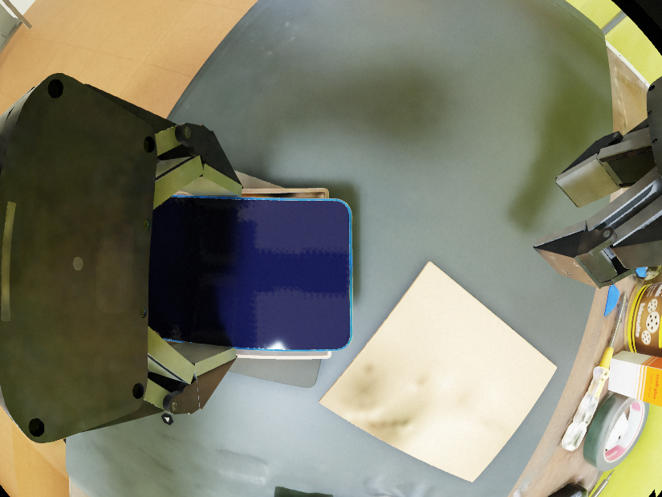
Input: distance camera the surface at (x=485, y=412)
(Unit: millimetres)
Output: around 198 millimetres
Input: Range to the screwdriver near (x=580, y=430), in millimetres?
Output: around 187 millimetres
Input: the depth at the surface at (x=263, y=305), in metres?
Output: around 0.149 metres
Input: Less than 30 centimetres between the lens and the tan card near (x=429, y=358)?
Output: yes
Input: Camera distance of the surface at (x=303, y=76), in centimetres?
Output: around 21.5 centimetres
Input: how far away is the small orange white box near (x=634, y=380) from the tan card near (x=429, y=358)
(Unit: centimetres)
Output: around 23.3 centimetres
